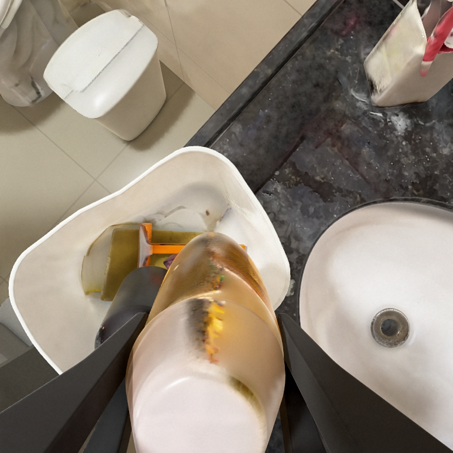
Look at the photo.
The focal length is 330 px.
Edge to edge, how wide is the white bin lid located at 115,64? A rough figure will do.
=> ~30 centimeters
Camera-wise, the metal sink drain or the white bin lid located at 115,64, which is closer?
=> the metal sink drain
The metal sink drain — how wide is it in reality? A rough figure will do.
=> ~6 centimeters
